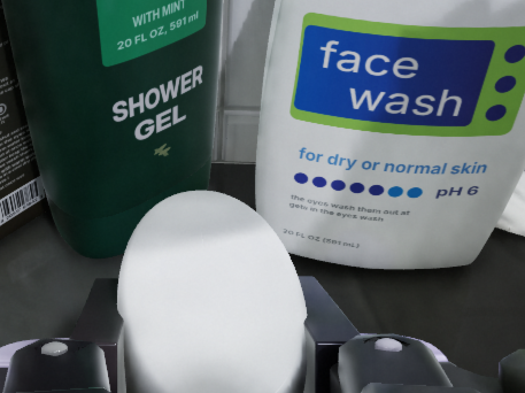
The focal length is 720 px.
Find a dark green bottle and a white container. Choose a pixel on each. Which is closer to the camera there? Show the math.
Dark green bottle: at (137, 61), depth ≈ 24.5 cm
White container: at (247, 308), depth ≈ 11.1 cm
Depths: 11.1 < 24.5
Answer: white container
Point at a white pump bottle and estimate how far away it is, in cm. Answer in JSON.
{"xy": [385, 9], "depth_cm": 22.4}
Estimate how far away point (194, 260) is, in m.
0.12
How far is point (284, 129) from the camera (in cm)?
26.4
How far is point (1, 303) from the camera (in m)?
0.29
